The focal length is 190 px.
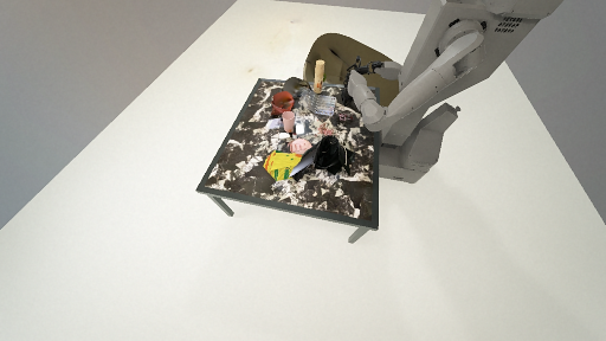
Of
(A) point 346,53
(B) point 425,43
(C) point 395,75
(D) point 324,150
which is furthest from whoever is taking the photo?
(A) point 346,53

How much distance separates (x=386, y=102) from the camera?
2001mm

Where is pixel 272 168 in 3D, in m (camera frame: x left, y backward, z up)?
(0.176, -1.108, 0.010)

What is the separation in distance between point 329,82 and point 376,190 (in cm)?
168.7

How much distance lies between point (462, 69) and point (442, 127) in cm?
62.0

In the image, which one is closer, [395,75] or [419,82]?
[419,82]

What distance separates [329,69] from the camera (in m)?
2.461

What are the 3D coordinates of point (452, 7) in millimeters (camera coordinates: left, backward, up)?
(-618, -783, 672)

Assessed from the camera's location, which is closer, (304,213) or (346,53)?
(304,213)

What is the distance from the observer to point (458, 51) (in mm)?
763

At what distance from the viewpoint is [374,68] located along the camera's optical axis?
4.425ft

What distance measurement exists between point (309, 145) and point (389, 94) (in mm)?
1391

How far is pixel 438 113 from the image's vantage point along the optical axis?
4.207 ft

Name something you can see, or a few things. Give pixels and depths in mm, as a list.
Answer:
- cream speckled cylinder (317, 81): 1456 mm
- pink round case (302, 143): 1265 mm
- clear compartment box (324, 107): 1438 mm
- black bag (331, 143): 1224 mm
- rust-red container (279, 103): 1443 mm

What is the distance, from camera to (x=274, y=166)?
3.660 feet

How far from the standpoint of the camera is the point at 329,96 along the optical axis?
1.502 m

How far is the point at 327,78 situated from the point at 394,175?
1.480 metres

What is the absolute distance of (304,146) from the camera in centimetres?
125.4
